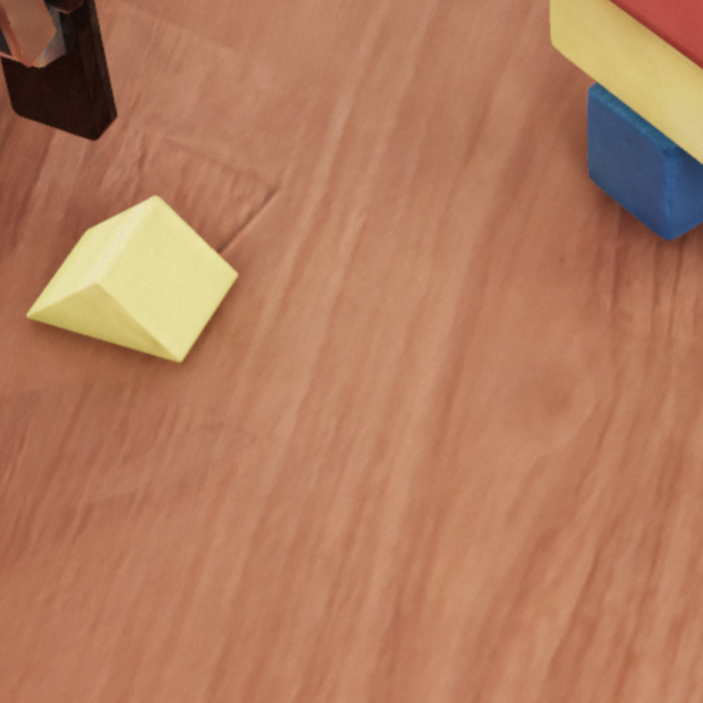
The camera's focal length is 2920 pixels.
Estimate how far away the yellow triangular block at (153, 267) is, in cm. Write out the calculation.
Real size ≈ 3.3 cm
Edges: (102, 340), (186, 222)
Apparent size = sqrt((186 - 102)^2 + (340 - 222)^2) = 145 px
Distance = focal length * real size / apparent size = 2920 * 3.3 / 145 = 66.5 cm
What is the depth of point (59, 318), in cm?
66.9
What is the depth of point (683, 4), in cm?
63.7
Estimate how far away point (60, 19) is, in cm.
57.2
